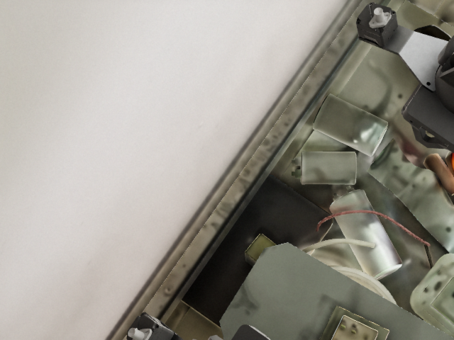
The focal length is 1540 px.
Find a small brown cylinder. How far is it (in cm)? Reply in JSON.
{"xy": [446, 180], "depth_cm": 147.6}
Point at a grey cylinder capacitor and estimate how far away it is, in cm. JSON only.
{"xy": [338, 173], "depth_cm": 147.0}
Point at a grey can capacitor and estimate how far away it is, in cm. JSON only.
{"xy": [330, 118], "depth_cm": 147.9}
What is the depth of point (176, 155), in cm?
124.5
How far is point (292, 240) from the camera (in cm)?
147.1
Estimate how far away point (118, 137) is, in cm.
107.1
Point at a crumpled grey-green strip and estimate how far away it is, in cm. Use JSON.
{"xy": [440, 224], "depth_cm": 146.7}
